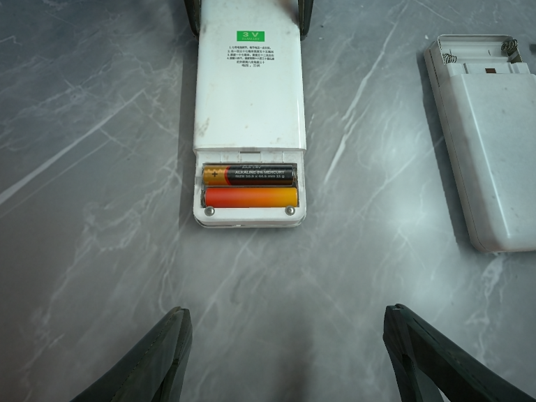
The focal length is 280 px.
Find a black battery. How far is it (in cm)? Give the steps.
Location: (271, 176)
Opposite edges: (202, 175), (293, 175)
Apparent size = 293 − 202 = 91 px
Actual size ≈ 4.3 cm
Depth = focal length × actual size ÷ apparent size = 280 × 4.3 ÷ 91 = 13.2 cm
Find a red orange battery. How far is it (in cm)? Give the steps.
Location: (284, 200)
Opposite edges: (204, 197), (298, 197)
Apparent size = 298 − 204 = 94 px
Actual size ≈ 4.3 cm
Depth = focal length × actual size ÷ apparent size = 280 × 4.3 ÷ 94 = 12.8 cm
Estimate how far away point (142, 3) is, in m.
0.176
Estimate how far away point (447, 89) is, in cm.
15.6
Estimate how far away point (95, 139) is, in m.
0.148
